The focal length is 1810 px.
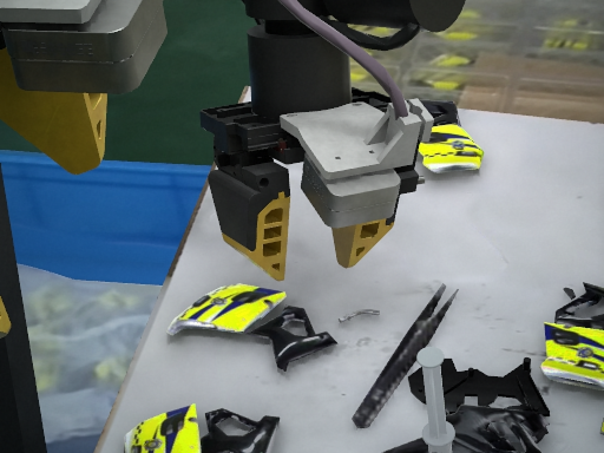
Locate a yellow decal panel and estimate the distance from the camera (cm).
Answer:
[573,360], 103.2 cm

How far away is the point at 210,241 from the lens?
45.23 inches

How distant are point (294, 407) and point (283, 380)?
2.3 centimetres

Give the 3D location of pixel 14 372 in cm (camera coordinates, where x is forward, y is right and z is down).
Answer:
(141.5, -22.4, 11.4)

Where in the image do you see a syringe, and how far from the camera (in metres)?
[442,435], 0.876 metres

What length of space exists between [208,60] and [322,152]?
5.787 ft

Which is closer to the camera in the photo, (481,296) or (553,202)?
(481,296)

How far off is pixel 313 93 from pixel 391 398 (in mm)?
180

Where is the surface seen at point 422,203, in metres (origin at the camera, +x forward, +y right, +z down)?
(1.174, 0.078, -0.015)

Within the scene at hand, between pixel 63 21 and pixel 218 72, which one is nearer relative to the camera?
pixel 63 21

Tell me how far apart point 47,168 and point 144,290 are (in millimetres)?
167

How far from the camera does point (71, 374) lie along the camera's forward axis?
1834mm

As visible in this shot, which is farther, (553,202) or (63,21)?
(553,202)

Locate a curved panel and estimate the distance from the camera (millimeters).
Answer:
[212,314], 1072 millimeters

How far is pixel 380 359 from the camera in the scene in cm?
105.9

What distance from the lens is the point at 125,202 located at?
1956mm

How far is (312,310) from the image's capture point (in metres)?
1.09

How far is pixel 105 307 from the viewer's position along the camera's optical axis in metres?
1.91

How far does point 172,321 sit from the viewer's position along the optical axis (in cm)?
107.3

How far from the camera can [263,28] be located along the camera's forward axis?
1.02 meters
